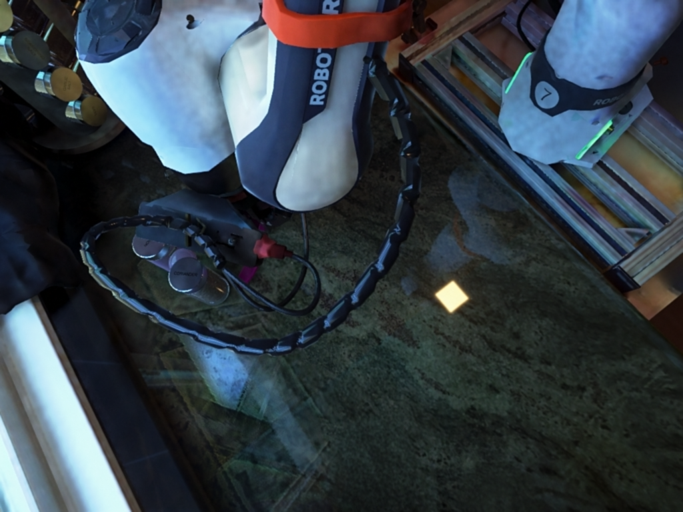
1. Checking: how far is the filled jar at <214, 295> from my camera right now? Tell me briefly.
53.1 centimetres, roughly.
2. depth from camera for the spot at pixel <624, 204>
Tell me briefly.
Somewhere near 56.8 centimetres.
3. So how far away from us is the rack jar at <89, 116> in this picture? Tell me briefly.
Looks like 59.3 centimetres.
